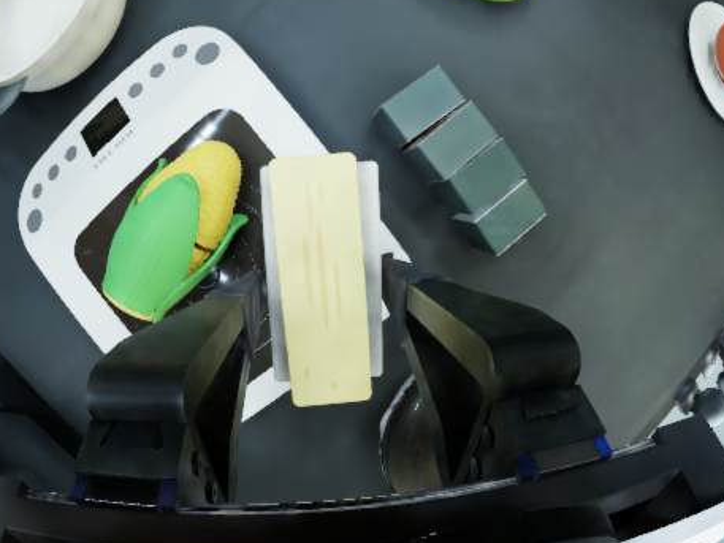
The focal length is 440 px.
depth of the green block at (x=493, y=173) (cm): 19.0
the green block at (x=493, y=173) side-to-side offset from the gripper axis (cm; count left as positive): -8.3
